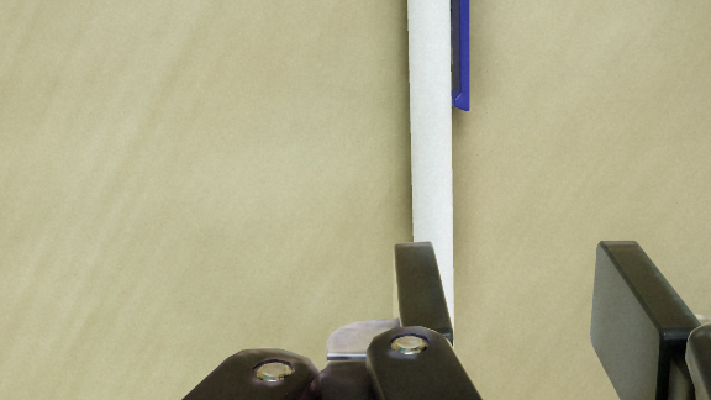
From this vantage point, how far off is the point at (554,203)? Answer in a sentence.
Seen from the camera, the point at (554,203) lies at a depth of 9.6 inches.
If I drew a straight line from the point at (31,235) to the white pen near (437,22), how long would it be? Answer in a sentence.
The direct distance between the point at (31,235) and the white pen near (437,22) works out to 4.8 inches.
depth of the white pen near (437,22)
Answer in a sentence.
The depth at the white pen near (437,22) is 8.6 inches.
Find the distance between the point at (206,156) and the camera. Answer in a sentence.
The point at (206,156) appears at a camera distance of 9.4 inches.
